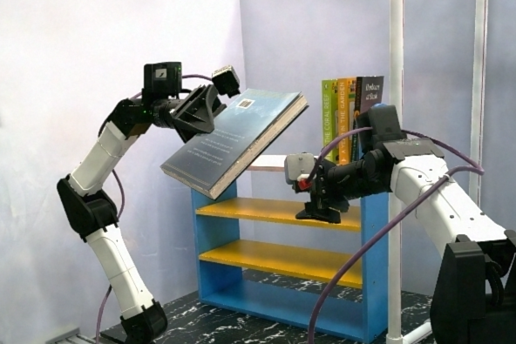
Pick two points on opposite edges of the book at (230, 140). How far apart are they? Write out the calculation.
Actual size ~ 21.5 cm
Endpoints: (186, 185), (279, 92)
Apparent size = sqrt((279 - 186)**2 + (185 - 92)**2) = 132 px
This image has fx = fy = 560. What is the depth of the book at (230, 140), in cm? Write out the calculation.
Depth = focal length * actual size / apparent size = 560 * 21.5 / 132 = 91.2 cm
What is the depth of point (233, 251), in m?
1.597
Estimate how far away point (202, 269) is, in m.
1.599
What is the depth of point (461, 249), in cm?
56.4
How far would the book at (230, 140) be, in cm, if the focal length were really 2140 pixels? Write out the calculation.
Depth = focal length * actual size / apparent size = 2140 * 21.5 / 132 = 348.6 cm
